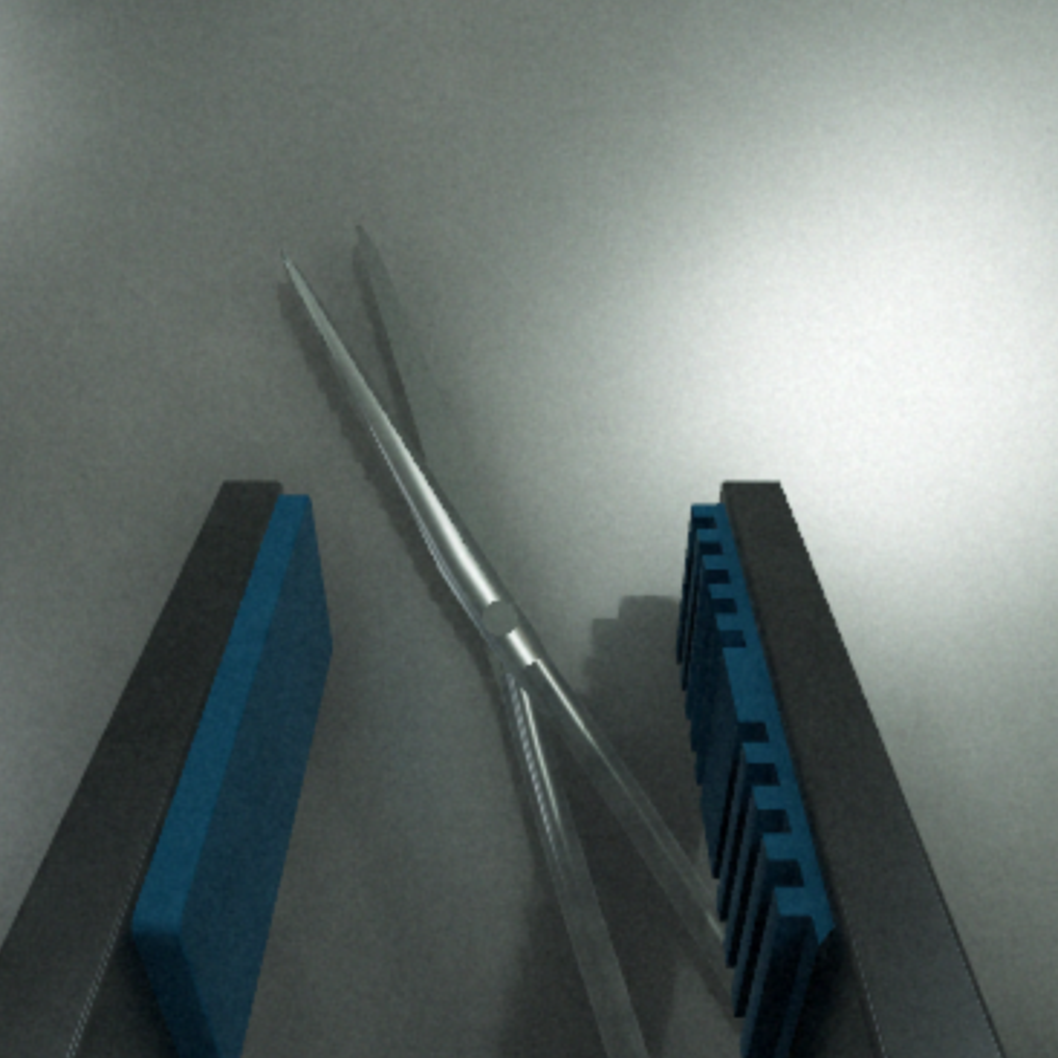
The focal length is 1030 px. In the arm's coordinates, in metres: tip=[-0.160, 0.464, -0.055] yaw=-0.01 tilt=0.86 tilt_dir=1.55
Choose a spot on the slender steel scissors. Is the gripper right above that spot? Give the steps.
Slender steel scissors: pixel (437, 515)
Spot straight below the gripper: (505, 587)
Error right in the image ~ -0.008 m
Error up in the image ~ 0.009 m
Image right, in the arm's axes = (cos(yaw), sin(yaw)) = (cos(-0.01), sin(-0.01)) = (1.000, -0.010)
Image up, in the arm's axes = (-sin(yaw), cos(yaw)) = (0.010, 1.000)
Move = error right * image right + error up * image up = -0.008 * (1.000, -0.010) + 0.009 * (0.010, 1.000) = (-0.008, 0.009) m
New position = tip + move = (-0.160, 0.464) + (-0.008, 0.009) = (-0.168, 0.473) m
Length of the move = sqrt((-0.008)**2 + 0.009**2) = 0.012 m
Lined up (within 0.02 m)? 0.012 < 0.02, so yes
